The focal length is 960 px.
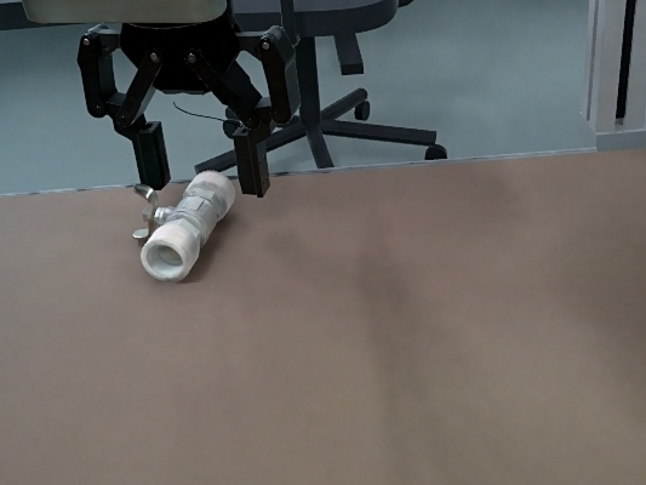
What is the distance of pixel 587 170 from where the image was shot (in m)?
0.736

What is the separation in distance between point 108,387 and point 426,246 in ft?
0.768

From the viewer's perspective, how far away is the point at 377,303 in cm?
60.2

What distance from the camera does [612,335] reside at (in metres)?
0.557

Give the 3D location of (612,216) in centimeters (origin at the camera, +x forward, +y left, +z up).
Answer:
(67.3, -20.4, 1.8)

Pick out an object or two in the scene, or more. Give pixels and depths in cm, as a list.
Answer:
- valve (165, 244): 62.3 cm

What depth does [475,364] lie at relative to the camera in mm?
543

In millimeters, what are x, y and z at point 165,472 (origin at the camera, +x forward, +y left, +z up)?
(487, 80, -116)

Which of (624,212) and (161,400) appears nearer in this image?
(161,400)

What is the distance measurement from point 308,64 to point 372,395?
1.841 m

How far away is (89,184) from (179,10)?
78.74 inches

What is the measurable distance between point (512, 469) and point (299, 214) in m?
0.294

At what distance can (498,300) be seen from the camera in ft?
1.954

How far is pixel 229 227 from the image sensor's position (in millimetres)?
699

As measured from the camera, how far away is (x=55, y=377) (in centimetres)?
56.0

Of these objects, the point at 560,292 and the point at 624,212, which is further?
the point at 624,212

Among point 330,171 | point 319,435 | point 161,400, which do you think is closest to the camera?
point 319,435

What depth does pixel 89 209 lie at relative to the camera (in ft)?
2.423
